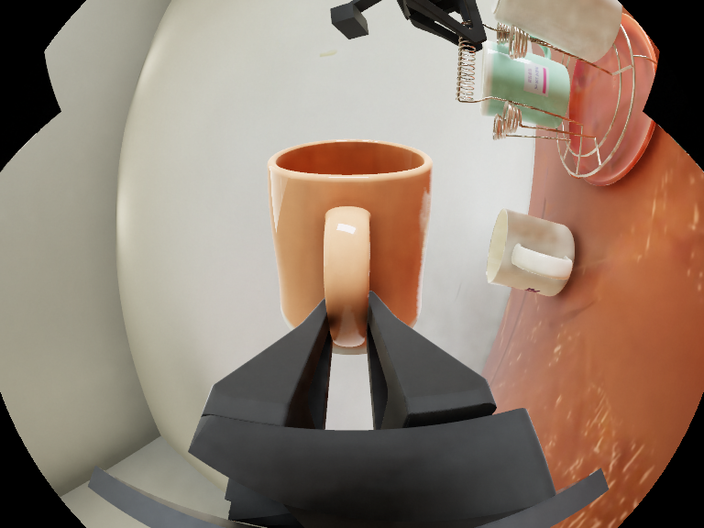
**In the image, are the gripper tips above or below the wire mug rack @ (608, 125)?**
below

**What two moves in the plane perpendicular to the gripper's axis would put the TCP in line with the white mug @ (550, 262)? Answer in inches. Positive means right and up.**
(+6.9, -0.5)

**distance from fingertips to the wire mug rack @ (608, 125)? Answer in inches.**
11.4

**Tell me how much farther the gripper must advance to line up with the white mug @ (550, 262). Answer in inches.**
2.4

